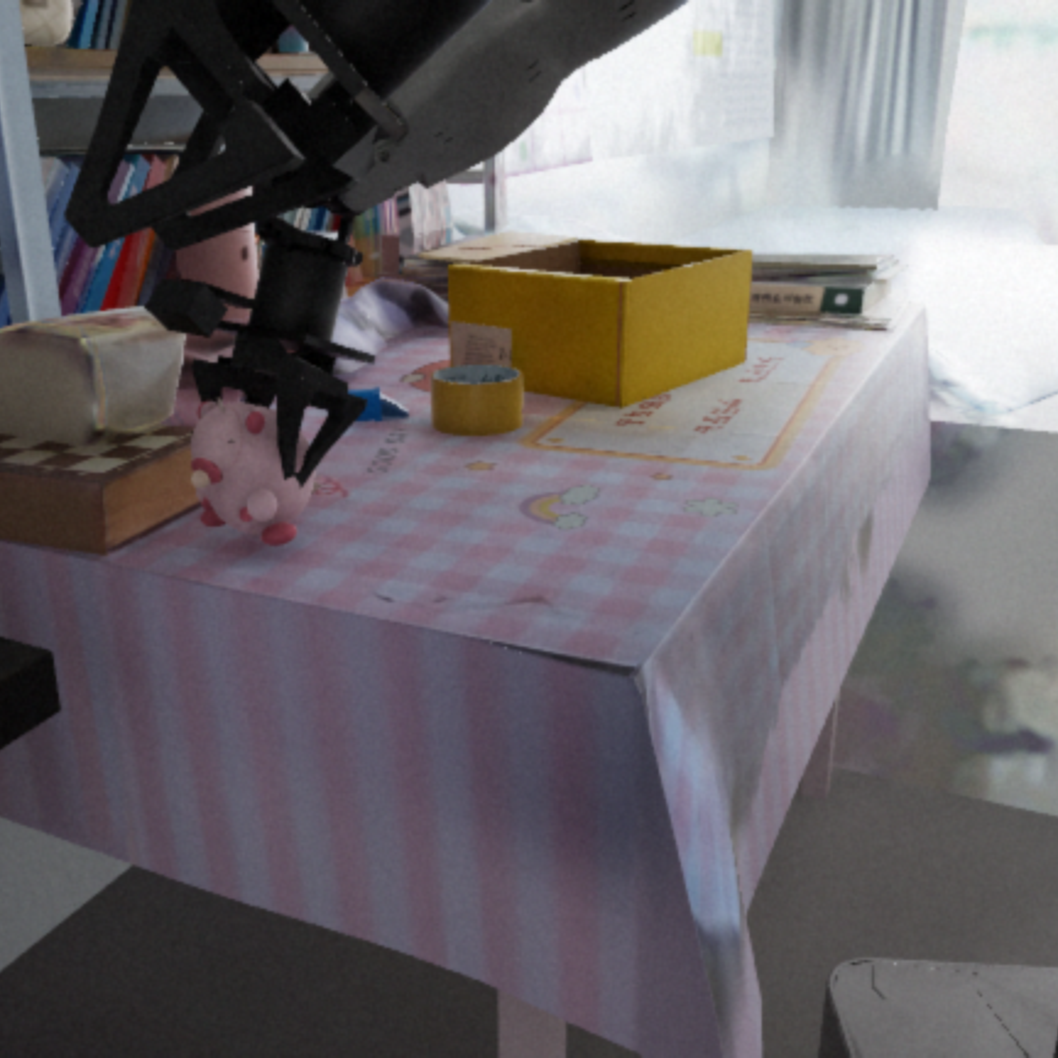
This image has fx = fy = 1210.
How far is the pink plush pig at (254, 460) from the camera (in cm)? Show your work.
Real size ≈ 8.3 cm
Edges: (237, 531), (268, 409)
Size in the image = √((268 - 237)² + (531 - 409)²) = 126 px
Depth = focal length × real size / size in the image = 1210 × 8.3 / 126 = 79.7 cm
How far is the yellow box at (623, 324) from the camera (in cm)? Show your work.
Real size ≈ 31.6 cm
Edges: (448, 313), (746, 332)
Size in the image = √((746 - 448)² + (332 - 313)²) = 299 px
Depth = focal length × real size / size in the image = 1210 × 31.6 / 299 = 127.9 cm
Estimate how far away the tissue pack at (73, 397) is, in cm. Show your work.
Real size ≈ 10.0 cm
Edges: (65, 316), (79, 445)
Size in the image = √((79 - 65)² + (445 - 316)²) = 130 px
Depth = focal length × real size / size in the image = 1210 × 10.0 / 130 = 93.1 cm
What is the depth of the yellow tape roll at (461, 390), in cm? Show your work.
Real size ≈ 8.1 cm
Edges: (431, 400), (524, 400)
Size in the image = 524 - 431 = 93 px
Depth = focal length × real size / size in the image = 1210 × 8.1 / 93 = 105.4 cm
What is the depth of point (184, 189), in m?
0.381
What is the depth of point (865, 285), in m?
1.466
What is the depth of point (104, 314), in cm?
91.6
